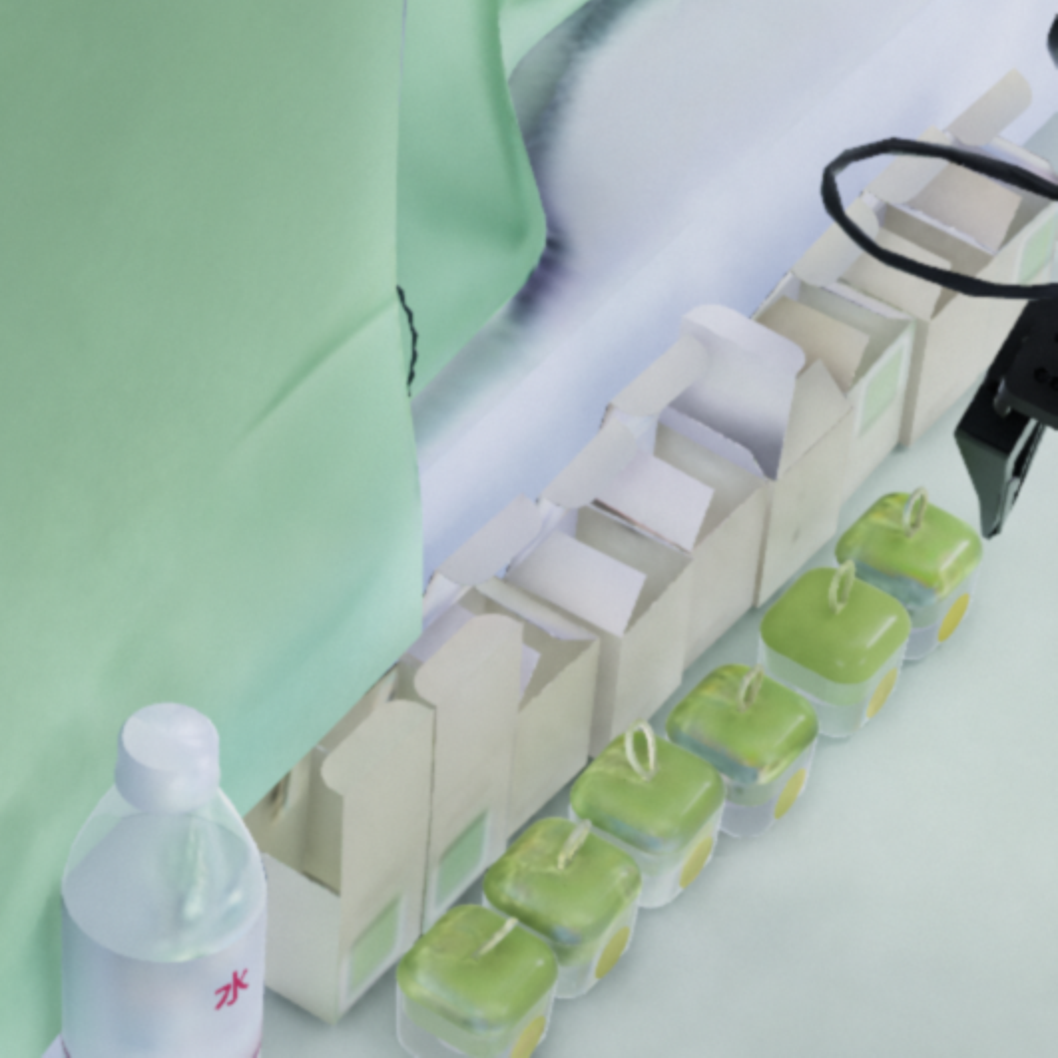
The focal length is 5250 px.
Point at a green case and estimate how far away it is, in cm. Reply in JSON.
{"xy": [740, 738], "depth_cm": 183.5}
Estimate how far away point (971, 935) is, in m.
1.83
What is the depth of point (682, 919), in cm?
183.0
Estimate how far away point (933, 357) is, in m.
1.99
